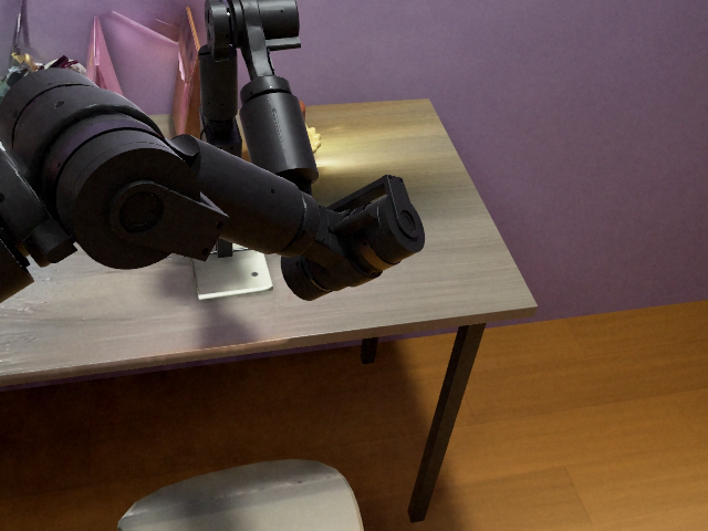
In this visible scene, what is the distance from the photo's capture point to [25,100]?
558mm

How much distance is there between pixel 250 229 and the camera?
0.70 metres

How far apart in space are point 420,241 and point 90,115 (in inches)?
15.17

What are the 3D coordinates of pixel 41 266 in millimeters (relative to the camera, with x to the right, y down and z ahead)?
(-209, 0, 534)

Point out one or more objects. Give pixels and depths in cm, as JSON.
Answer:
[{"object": "white board", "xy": [238, 274], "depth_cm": 118.3}]

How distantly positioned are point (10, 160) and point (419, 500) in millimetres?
1358

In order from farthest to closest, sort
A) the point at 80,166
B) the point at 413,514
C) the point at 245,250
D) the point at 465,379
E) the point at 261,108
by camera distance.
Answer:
the point at 413,514
the point at 465,379
the point at 245,250
the point at 261,108
the point at 80,166

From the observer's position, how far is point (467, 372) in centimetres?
138.4

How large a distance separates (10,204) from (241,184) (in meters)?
0.22

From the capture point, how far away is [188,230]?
0.53 meters

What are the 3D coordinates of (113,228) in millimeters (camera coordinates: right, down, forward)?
(-148, -23, 492)

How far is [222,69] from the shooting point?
0.96 m

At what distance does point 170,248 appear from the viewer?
52.4 cm

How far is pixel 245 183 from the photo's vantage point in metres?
0.68

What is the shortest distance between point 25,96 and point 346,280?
368 mm

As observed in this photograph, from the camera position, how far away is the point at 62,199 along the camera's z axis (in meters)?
0.49

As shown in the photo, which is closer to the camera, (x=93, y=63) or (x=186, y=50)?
(x=93, y=63)

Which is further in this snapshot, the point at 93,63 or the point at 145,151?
the point at 93,63
